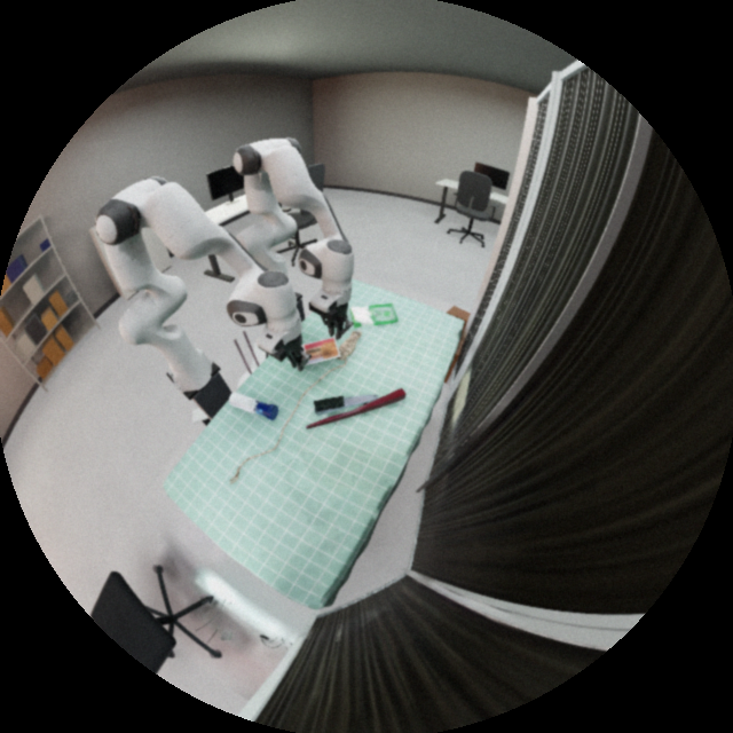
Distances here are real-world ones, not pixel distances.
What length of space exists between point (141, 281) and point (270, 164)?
0.46m

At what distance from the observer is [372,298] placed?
114.0 centimetres

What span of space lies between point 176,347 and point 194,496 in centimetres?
45.7

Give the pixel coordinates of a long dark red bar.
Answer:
[376, 403]

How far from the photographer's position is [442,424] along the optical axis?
1.39m

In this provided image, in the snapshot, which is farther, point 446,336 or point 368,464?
point 446,336

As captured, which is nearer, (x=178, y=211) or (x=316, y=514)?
(x=178, y=211)

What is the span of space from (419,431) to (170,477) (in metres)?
0.80

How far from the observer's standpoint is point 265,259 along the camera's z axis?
2.821 feet

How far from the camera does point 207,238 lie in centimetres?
41.7

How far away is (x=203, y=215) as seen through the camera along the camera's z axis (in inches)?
15.46

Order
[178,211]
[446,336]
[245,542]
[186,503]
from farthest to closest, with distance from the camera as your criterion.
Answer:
[446,336] > [186,503] > [245,542] > [178,211]

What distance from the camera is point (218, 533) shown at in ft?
1.69

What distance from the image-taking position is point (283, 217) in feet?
2.63

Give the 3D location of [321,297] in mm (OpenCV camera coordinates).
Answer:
(-129, -197, 706)

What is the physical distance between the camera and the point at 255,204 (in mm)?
694

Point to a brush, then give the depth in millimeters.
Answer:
(322, 409), 759 millimeters

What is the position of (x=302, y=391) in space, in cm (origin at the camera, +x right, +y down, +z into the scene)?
(-20.8, 8.0, 82.0)

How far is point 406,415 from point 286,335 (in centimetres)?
42.4
